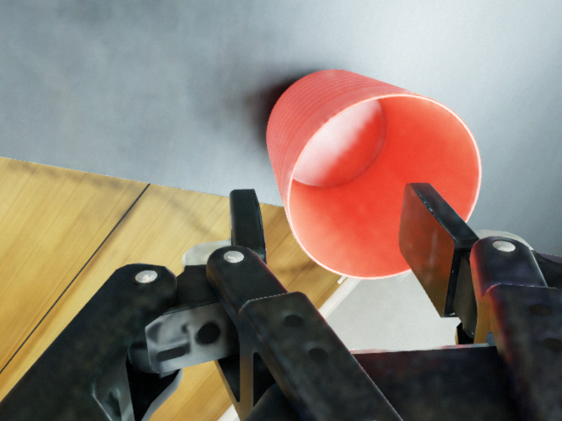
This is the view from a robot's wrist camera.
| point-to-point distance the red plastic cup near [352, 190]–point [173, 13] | 12.4 centimeters |
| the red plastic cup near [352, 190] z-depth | 30.0 centimeters |
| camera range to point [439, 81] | 29.9 centimeters |
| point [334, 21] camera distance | 27.6 centimeters |
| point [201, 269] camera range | 12.6 centimeters |
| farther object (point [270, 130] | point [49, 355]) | point [270, 130] |
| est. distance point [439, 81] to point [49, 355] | 25.5 centimeters |
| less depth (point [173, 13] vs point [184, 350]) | point [184, 350] |
